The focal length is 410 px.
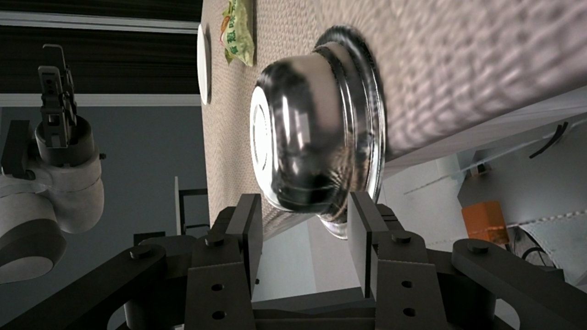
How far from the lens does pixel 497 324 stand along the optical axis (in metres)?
0.11

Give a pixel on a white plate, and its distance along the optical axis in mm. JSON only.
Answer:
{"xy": [202, 63], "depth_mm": 1015}

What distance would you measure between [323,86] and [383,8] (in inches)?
1.84

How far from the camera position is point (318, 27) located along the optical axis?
28.2cm

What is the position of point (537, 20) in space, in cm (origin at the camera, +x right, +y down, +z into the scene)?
(6.9, -4.1, 11.7)

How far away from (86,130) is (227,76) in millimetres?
231

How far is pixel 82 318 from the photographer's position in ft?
0.27

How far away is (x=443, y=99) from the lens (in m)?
0.16

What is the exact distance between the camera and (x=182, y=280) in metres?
0.11

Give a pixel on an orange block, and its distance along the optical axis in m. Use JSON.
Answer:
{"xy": [476, 222], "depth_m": 1.056}

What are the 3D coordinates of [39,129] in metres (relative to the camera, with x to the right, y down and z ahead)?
(-0.371, -0.053, 0.605)

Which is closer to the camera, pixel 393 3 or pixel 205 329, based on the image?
pixel 205 329

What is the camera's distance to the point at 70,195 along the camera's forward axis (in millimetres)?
662

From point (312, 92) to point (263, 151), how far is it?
0.05 meters

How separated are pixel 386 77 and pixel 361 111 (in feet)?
0.07

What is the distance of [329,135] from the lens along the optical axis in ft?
0.69

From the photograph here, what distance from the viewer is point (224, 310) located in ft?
0.25

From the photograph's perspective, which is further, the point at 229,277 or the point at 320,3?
the point at 320,3

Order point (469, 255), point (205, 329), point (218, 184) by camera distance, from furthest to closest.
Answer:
point (218, 184)
point (469, 255)
point (205, 329)
